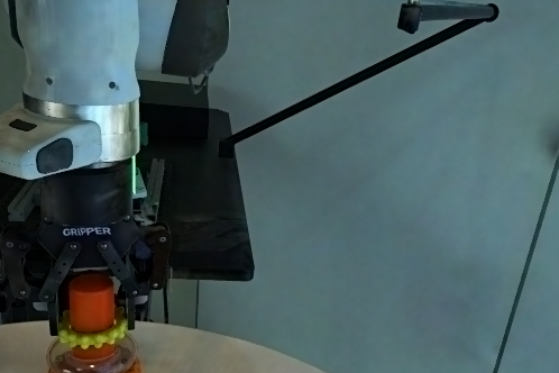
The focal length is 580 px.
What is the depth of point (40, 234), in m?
0.49
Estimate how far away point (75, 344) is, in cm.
53.0
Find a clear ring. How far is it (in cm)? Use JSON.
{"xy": [65, 361], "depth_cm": 53.5}
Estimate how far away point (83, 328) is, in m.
0.53
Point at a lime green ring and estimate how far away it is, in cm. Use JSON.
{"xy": [120, 319], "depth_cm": 55.9}
